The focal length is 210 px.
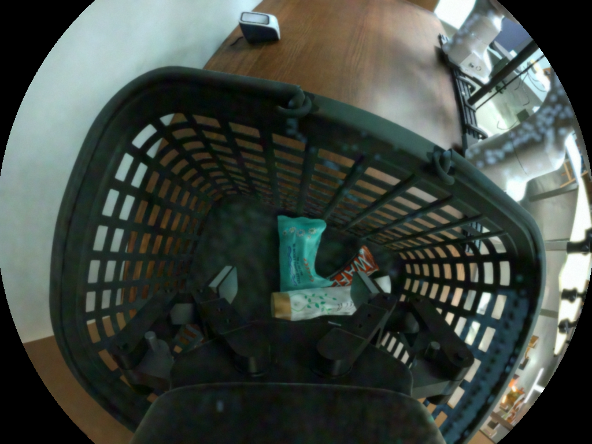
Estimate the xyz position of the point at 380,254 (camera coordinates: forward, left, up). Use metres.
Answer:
(0.336, -0.146, -0.056)

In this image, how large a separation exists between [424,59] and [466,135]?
1.082ft

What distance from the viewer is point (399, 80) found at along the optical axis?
1.367 feet

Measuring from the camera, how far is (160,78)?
0.339 feet

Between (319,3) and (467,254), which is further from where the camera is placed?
(319,3)

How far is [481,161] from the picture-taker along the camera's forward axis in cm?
30.3

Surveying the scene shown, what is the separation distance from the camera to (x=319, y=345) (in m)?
0.06

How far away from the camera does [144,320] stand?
0.210 feet

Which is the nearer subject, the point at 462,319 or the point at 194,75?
the point at 194,75

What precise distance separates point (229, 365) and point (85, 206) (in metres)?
0.17

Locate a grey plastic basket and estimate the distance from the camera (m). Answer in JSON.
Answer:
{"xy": [316, 123], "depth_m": 0.110}

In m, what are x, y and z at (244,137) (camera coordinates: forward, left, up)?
(0.152, 0.041, 0.067)

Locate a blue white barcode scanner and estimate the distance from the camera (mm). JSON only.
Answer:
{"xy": [259, 29], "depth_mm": 376}

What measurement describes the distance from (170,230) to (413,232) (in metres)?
0.30

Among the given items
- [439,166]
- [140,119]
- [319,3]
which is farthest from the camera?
[319,3]

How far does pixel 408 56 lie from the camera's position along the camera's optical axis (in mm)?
433

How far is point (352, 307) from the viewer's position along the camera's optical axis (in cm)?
28.2

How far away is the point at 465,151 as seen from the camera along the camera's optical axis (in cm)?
36.2

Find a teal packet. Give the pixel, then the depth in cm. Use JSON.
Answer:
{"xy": [298, 256], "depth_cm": 28.5}

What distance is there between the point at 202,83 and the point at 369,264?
308 mm
